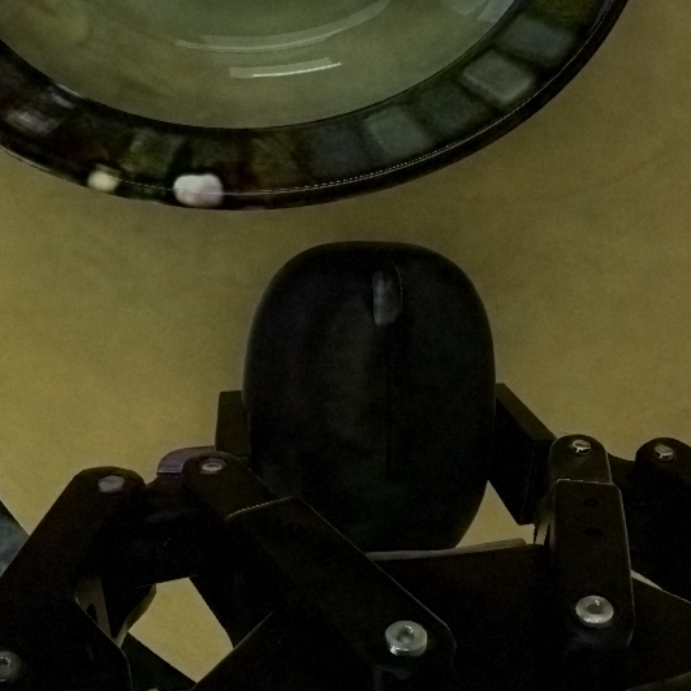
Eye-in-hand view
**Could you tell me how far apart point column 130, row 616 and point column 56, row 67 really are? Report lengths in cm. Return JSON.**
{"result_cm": 12.5}

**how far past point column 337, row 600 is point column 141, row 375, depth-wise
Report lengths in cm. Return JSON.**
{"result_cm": 12.3}

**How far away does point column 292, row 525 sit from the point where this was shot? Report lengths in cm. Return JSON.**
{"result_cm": 9.3}

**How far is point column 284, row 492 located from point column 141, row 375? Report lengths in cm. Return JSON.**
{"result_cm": 8.0}

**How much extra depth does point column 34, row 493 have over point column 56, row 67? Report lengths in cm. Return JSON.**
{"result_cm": 7.3}

